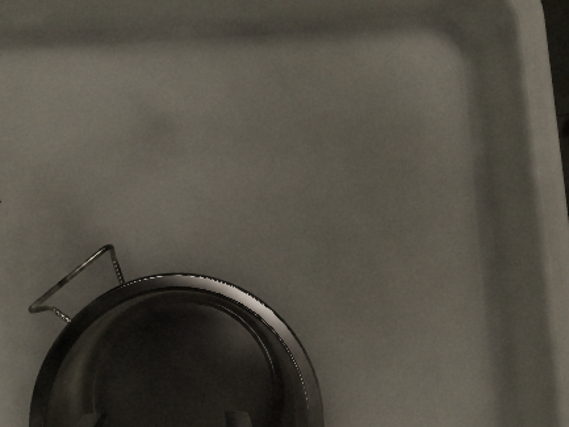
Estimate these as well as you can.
Operator: Range to the point at 459,396? Reply in plain English.
Robot: In this image, the depth of the point at 459,396 is roughly 24 centimetres.
Operator: What's the depth of the point at 159,78 in this frame? Reply in plain English.
Robot: The distance from the camera to the point at 159,78 comes out to 23 centimetres.
Operator: Estimate how far from the lens the point at 266,258 is. Reply in plain English.
Robot: In camera coordinates, the point at 266,258 has a depth of 23 centimetres.
Operator: How far does the camera sit from the point at 30,260? Reply in plain English.
Robot: The range from the camera to the point at 30,260 is 22 centimetres.
